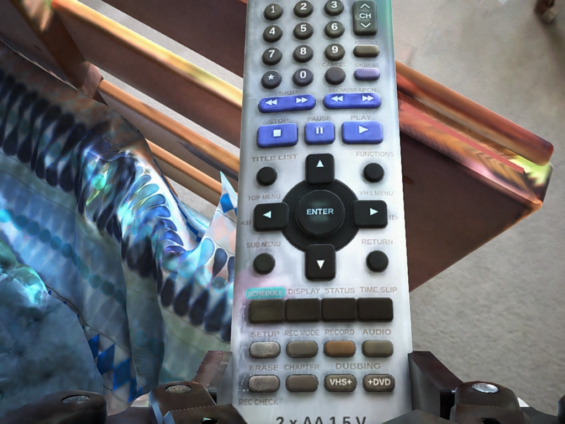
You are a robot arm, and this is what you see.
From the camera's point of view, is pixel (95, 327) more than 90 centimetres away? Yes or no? No.
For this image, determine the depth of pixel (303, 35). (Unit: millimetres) Roughly 190 millimetres.
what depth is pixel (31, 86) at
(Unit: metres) 0.719 metres.
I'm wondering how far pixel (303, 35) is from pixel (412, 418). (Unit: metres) They're about 0.172 metres apart.
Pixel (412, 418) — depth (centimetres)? Roughly 3.2 centimetres.
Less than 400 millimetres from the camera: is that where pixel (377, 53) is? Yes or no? Yes.
